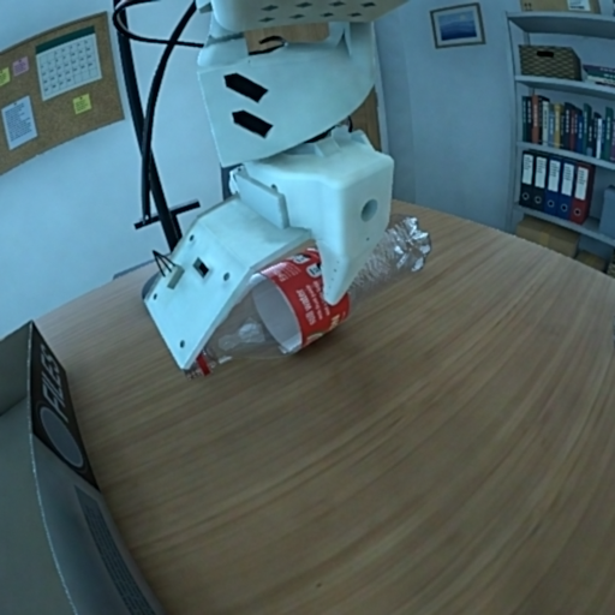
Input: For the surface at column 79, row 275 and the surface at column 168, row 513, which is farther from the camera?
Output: the surface at column 79, row 275
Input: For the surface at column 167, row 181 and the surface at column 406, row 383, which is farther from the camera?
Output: the surface at column 167, row 181
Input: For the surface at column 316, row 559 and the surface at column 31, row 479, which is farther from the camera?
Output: the surface at column 31, row 479
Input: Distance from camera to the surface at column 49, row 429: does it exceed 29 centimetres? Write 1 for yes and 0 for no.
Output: 0
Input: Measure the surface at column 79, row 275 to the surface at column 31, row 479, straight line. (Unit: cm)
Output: 143.7 centimetres
